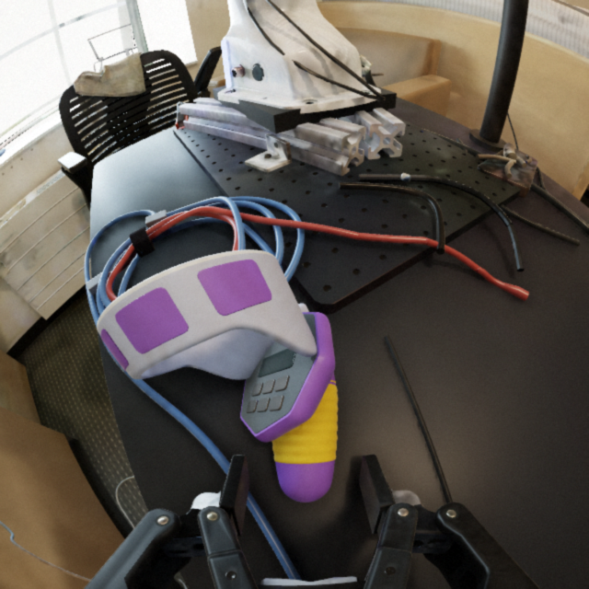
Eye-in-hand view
Query: Camera-to-toy at (x=266, y=334) range (inches)?
Result: approximately 4.0 inches
Query: what is distance of the cord at (x=463, y=187) to the camera
I need it in inches.
Result: approximately 9.6 inches
Query: Compare the office chair at (x=79, y=166) with pixel (x=474, y=333): which one is closer to the camera?
Result: pixel (x=474, y=333)
Query: Depth estimate for pixel (x=511, y=452), please. I need it in inches.
Result: approximately 5.0 inches
Query: Camera distance of pixel (x=433, y=408) (inches)?
Result: approximately 6.0 inches
Query: Which object has the greater depth, pixel (x=136, y=187) or the cloth at (x=123, y=75)?
Result: the cloth at (x=123, y=75)
Query: What's the camera's distance to pixel (x=24, y=429) (inches)?
Result: approximately 19.5 inches
Query: How far apart, point to point, are the toy at (x=266, y=334) and the cloth at (x=123, y=75) (inches)?
Result: approximately 41.8 inches
